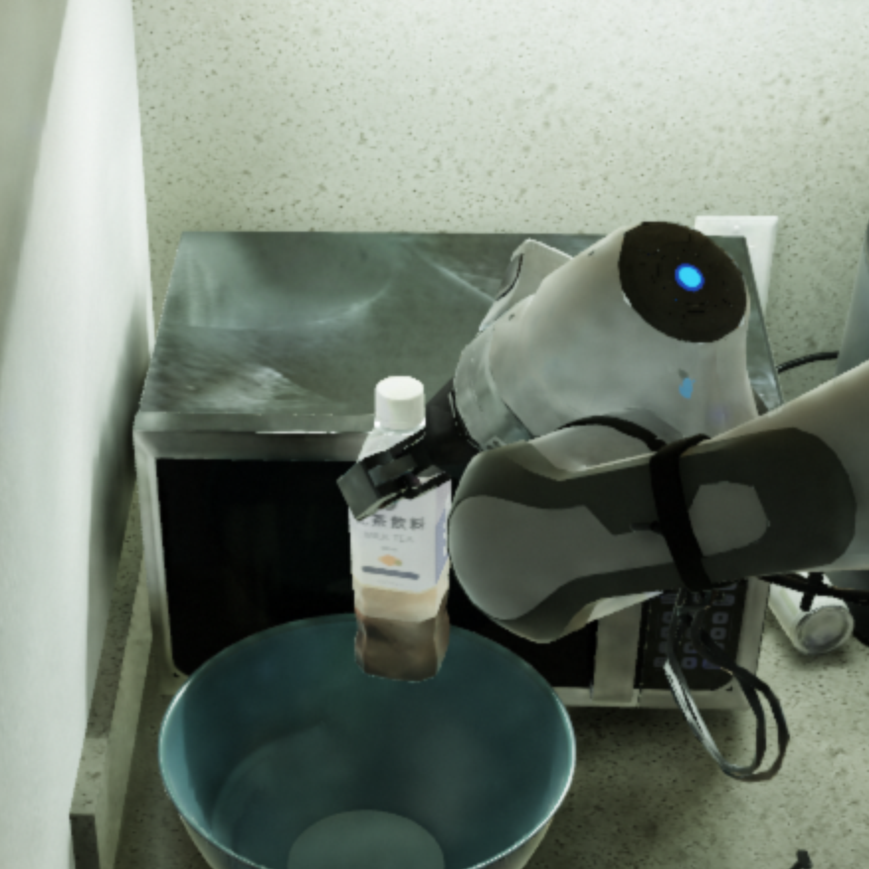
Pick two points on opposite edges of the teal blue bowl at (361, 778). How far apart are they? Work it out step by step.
Actual span: about 29.1 cm
Edges: (158, 756), (563, 798)
Span in pixels = sqrt((563 - 158)^2 + (798 - 756)^2) = 407 px
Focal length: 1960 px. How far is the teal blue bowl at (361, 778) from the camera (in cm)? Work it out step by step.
Depth = focal length * actual span / span in pixels = 1960 * 29.1 / 407 = 140.1 cm
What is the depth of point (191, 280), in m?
1.614
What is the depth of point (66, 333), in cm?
133.0
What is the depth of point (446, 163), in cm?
169.5
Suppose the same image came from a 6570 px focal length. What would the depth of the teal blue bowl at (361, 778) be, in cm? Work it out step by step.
Depth = focal length * actual span / span in pixels = 6570 * 29.1 / 407 = 469.7 cm
